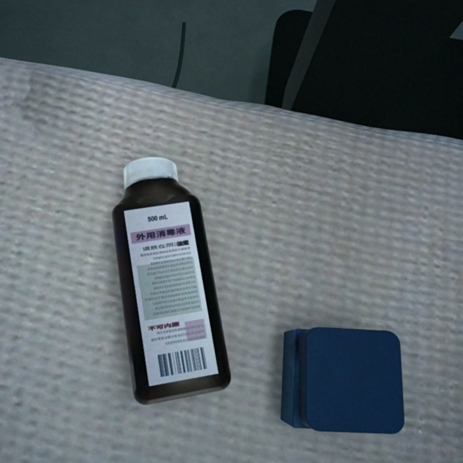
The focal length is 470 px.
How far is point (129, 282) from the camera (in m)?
0.299
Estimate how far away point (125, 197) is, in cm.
32.2
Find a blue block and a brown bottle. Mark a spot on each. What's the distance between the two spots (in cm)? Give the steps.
Blue block: at (322, 368), depth ≈ 29.3 cm
Brown bottle: at (184, 316), depth ≈ 29.5 cm
Offset in the image plane ≈ 9.2 cm
Depth offset = 29.5 - 29.3 = 0.2 cm
Distance = sqrt(offset in the image plane^2 + depth offset^2) = sqrt(9.2^2 + 0.2^2) = 9.2 cm
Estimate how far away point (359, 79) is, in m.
0.645
